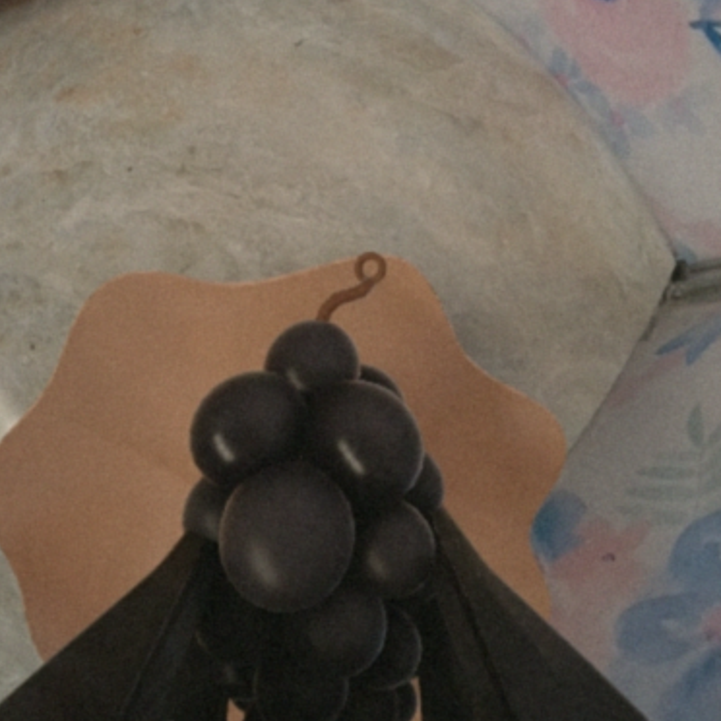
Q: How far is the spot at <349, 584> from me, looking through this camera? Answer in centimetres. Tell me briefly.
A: 6.8 cm from the camera.
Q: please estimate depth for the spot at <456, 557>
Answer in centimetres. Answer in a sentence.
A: I'd say 7.1 cm.
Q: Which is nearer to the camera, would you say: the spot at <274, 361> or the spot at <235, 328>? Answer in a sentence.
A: The closer one is the spot at <274, 361>.
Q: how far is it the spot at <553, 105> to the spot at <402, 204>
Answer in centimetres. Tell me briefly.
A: About 17.4 cm apart.
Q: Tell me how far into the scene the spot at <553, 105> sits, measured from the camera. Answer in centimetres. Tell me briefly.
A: About 25.1 cm.
